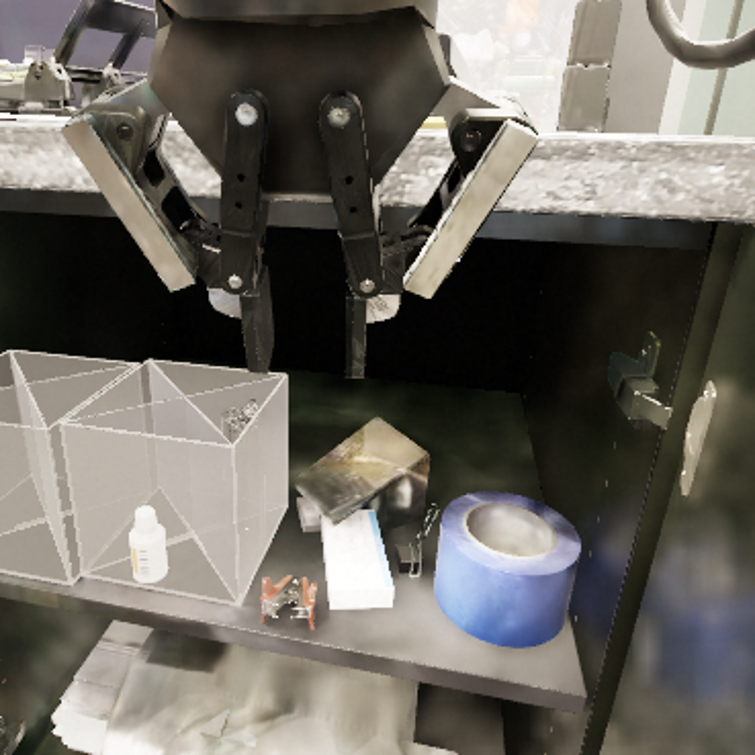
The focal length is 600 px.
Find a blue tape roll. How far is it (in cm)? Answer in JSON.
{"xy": [492, 567], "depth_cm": 45.5}
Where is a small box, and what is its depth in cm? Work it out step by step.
Location: (373, 463)
Edge pixels: (327, 522), (423, 449)
Apparent span = sqrt((423 - 327)^2 + (522 - 449)^2) = 121 px
Actual span: about 12.3 cm
Distance = focal length * actual span / apparent span = 600 * 12.3 / 121 = 61.0 cm
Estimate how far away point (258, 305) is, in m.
0.21
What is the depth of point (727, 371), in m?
0.28
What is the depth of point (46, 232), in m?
0.68
